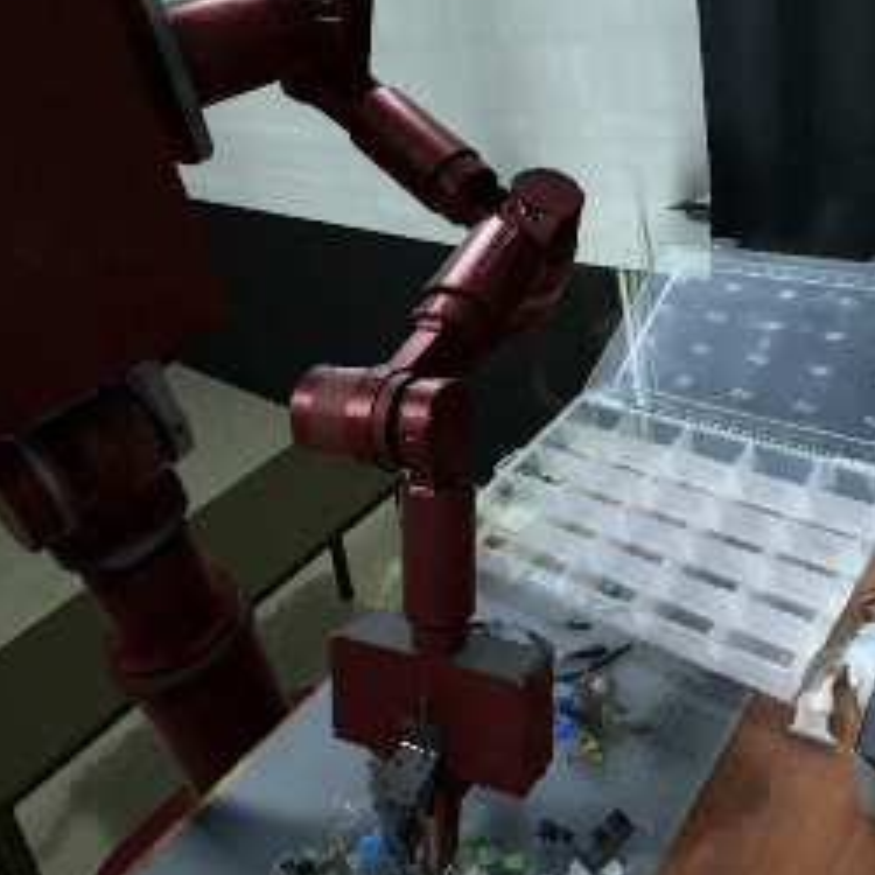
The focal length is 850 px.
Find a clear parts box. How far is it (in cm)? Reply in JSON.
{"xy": [771, 404], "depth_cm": 86.9}
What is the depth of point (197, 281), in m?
0.732
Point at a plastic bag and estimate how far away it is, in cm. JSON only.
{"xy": [817, 712], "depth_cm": 60.6}
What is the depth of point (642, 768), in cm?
60.8
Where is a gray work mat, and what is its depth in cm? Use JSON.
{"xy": [295, 789], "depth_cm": 63.8}
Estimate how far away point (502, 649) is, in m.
0.533
